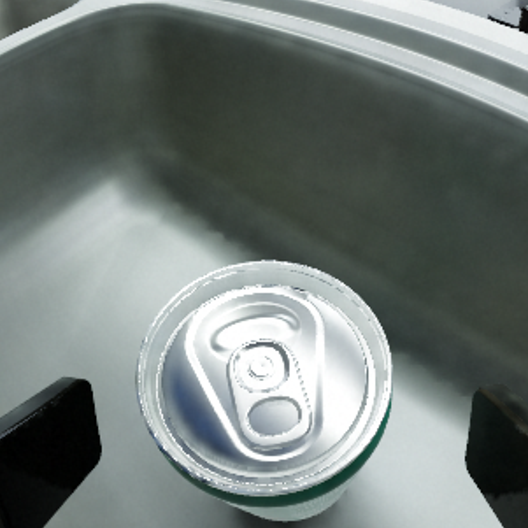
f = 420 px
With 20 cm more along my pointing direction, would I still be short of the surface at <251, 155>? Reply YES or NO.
NO
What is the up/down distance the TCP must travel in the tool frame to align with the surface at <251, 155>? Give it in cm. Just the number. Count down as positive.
-7.9
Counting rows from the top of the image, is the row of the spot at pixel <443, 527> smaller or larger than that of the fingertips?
larger
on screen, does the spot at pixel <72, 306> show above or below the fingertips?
above
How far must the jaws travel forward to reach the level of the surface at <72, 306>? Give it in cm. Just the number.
11.1
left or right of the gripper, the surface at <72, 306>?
left
